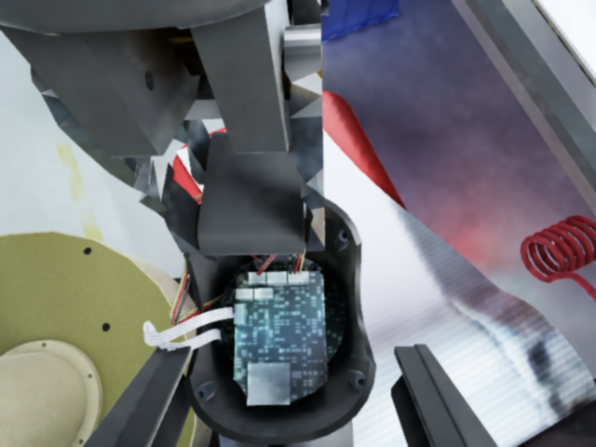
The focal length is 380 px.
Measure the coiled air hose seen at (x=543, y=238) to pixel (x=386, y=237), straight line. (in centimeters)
18.3 centimeters
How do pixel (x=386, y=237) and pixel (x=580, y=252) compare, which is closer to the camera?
pixel (x=580, y=252)
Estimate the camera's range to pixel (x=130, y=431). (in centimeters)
10.5 centimeters
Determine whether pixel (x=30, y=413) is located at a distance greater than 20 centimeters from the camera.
yes
